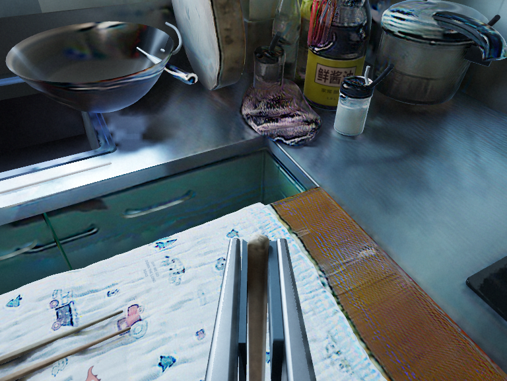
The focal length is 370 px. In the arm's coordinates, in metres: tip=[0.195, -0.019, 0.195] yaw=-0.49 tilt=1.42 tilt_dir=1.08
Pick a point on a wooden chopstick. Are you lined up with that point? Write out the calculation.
Wooden chopstick: pixel (30, 348)
Where the gripper would land if it went straight down: below the image
Gap right in the image ≈ -0.238 m
Gap up in the image ≈ 0.101 m
Image right, in the arm's axes = (cos(yaw), sin(yaw)) = (cos(-0.49), sin(-0.49)) = (0.882, -0.471)
Image up, in the arm's axes = (-sin(yaw), cos(yaw)) = (0.471, 0.882)
Move = gap right · image right + gap up · image up = -0.238 · (0.882, -0.471) + 0.101 · (0.471, 0.882) = (-0.162, 0.201) m
Goal = tip + move = (0.195, -0.019) + (-0.162, 0.201) = (0.033, 0.182) m
Distance to move = √((-0.162)² + 0.201²) = 0.258 m
Lined up (within 0.02 m)? 0.258 ≥ 0.02, so no
